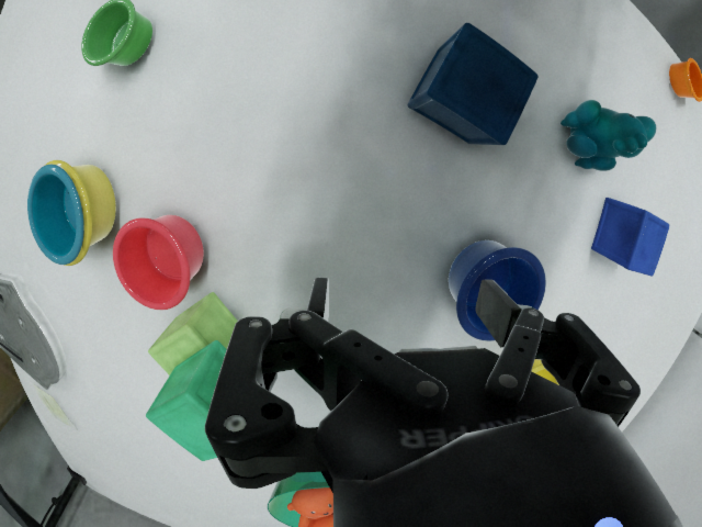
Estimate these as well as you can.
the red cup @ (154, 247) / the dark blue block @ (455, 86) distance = 24.4 centimetres
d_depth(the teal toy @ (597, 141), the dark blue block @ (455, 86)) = 2.7 centimetres
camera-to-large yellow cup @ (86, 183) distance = 16.3 centimetres
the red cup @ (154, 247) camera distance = 21.2 centimetres
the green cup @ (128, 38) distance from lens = 13.0 centimetres
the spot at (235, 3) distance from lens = 15.2 centimetres
